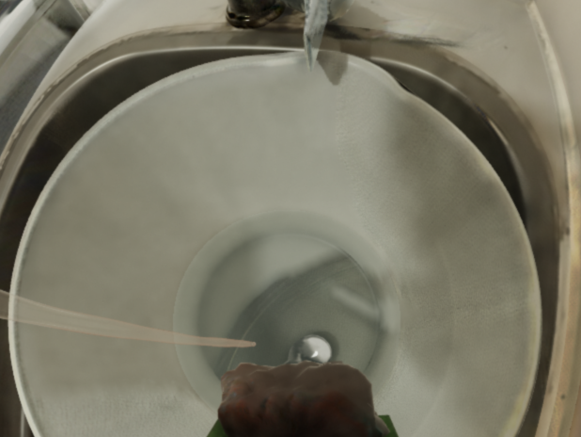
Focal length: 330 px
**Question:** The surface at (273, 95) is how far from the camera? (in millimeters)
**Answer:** 189 millimeters, roughly.

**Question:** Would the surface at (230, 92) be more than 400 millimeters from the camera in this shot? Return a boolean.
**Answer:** False

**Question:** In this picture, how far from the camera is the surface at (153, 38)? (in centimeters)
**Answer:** 24.8 centimeters.

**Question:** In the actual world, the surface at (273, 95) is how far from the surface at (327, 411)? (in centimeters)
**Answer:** Approximately 16.9 centimeters.

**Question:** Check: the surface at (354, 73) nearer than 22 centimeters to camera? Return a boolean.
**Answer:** True

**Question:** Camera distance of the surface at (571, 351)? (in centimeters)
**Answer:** It's roughly 11.9 centimeters from the lens.

